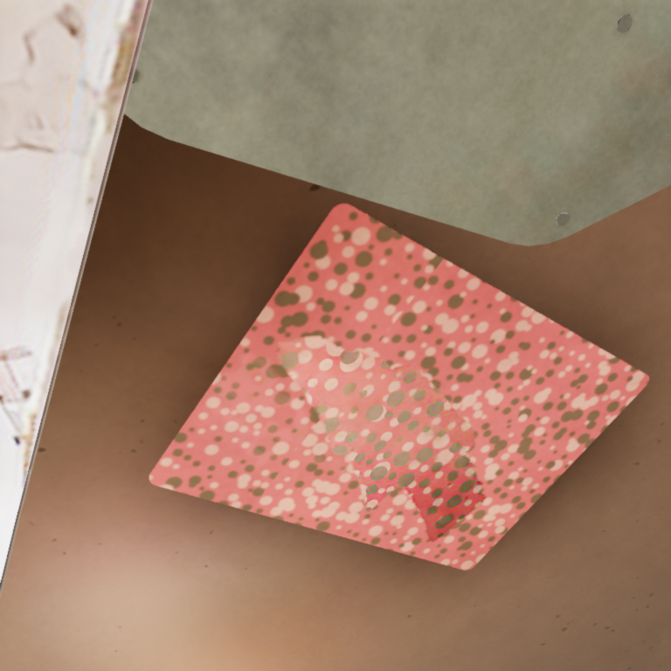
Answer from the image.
1. how far apart the spot at pixel x=203, y=72 and the spot at pixel x=270, y=3
I need it in millimeters.
61 millimetres
2. Report the point-to-point distance between the spot at pixel x=644, y=44 and the spot at pixel x=509, y=116. I need it in millimeters.
113 millimetres
3. Is the spot at pixel x=476, y=174 at a shallower depth than the spot at pixel x=270, y=3? Write 1 for yes and 0 for no.
0
4. For the spot at pixel x=203, y=72 and the spot at pixel x=503, y=215, whose distance to the camera is larger?
the spot at pixel x=503, y=215
5. Let me know the depth of the spot at pixel x=509, y=116. I need it in millimeters.
565 millimetres
6. How far off is the spot at pixel x=476, y=174 from the spot at pixel x=503, y=215? I need it in millimeters.
48 millimetres
7. How far is the spot at pixel x=644, y=44 from me, looking through this camera? I need it in millimeters.
563 millimetres
